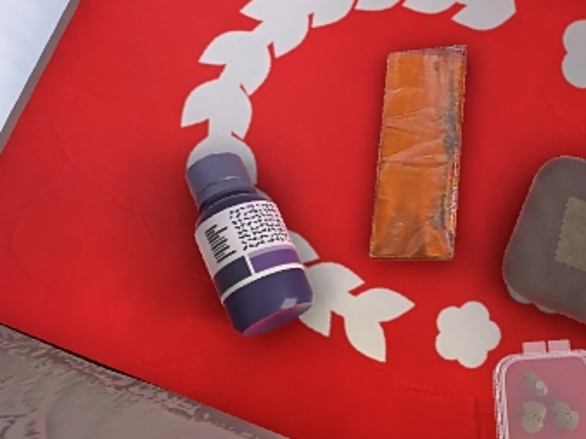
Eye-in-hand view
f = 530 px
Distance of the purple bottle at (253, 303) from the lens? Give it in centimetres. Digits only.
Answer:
16.2
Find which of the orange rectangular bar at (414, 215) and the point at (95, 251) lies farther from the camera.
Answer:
point at (95, 251)
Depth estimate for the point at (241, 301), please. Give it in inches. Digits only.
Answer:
6.4
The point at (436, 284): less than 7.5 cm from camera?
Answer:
No.
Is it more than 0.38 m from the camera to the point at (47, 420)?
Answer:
No.
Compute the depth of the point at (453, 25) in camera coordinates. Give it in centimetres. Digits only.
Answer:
19.9
